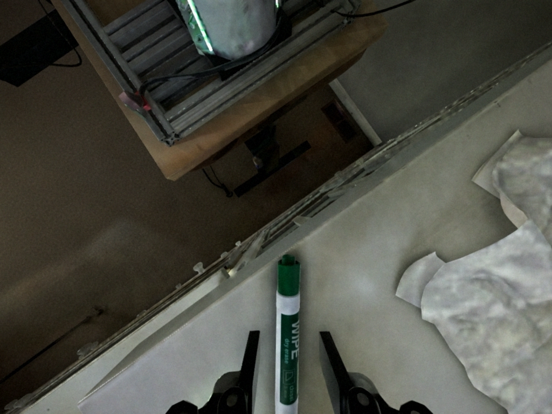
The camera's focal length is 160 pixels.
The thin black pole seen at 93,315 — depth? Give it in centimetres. 113 centimetres.
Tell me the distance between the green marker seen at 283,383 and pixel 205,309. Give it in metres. 0.08 metres.
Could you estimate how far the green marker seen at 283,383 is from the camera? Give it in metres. 0.12 metres.
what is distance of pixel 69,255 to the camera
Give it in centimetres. 119 centimetres.
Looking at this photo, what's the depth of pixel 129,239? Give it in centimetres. 120 centimetres.
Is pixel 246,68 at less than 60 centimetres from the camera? Yes.
